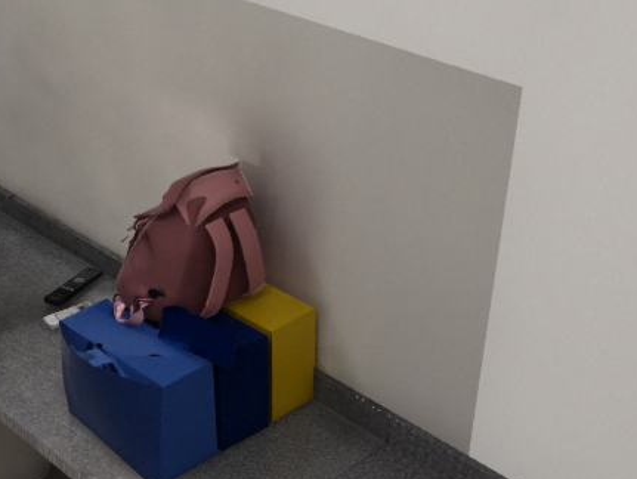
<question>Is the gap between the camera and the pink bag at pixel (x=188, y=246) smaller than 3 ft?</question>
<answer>Nope.</answer>
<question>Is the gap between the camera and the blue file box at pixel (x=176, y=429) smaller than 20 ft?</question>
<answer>Yep.</answer>
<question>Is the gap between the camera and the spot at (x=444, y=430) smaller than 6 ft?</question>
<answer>Nope.</answer>
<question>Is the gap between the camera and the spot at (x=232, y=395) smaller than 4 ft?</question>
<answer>Nope.</answer>
